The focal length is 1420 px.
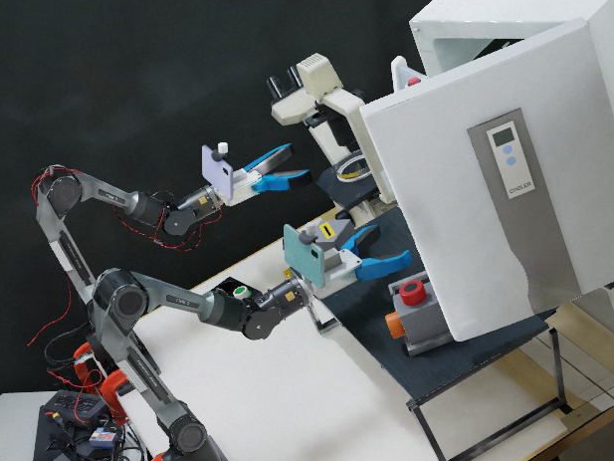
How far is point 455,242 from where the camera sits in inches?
86.30

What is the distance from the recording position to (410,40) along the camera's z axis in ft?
10.818

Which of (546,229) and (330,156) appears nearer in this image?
(546,229)

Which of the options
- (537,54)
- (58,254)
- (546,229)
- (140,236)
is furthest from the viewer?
(140,236)

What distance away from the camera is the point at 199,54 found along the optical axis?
3141 millimetres

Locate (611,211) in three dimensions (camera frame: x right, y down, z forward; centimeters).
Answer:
(47.1, -2.9, 221.4)

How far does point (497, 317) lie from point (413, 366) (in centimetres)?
17.8

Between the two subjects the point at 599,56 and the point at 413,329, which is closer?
the point at 599,56

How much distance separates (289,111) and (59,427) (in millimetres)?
839

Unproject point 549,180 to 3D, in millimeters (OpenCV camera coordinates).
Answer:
(368, -75, 2167)

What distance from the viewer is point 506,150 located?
6.968ft

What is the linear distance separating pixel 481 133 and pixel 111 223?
1317 mm

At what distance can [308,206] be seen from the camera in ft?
11.055

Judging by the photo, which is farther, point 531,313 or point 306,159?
point 306,159

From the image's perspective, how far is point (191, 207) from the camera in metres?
2.971

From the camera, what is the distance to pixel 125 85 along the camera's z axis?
311.0 cm

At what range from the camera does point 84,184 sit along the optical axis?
285.0 cm

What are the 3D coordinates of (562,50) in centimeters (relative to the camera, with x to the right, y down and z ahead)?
(37.1, -26.1, 207.3)

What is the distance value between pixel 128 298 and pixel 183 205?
0.662 m

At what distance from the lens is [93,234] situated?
10.541 ft

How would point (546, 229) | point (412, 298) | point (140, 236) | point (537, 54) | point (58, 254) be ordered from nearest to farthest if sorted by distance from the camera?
point (537, 54)
point (546, 229)
point (412, 298)
point (58, 254)
point (140, 236)

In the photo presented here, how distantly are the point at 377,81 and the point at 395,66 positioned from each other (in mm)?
603

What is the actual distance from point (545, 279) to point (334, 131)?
0.778m
